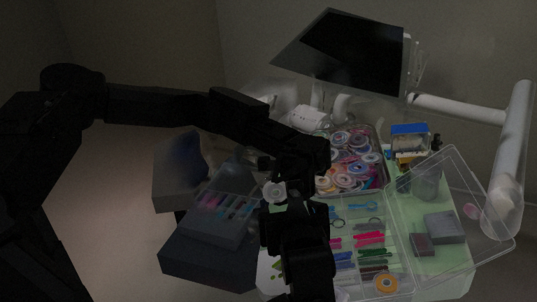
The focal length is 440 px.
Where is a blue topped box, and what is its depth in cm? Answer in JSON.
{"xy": [418, 136], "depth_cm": 108.1}
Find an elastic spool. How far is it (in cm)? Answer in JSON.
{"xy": [349, 181], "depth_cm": 107.1}
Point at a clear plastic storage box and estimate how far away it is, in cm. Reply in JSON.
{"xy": [456, 206], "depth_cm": 85.8}
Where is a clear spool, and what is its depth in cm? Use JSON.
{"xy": [276, 199], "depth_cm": 85.4}
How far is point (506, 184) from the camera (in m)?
0.999
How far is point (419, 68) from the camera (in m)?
1.349
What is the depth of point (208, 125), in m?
1.125
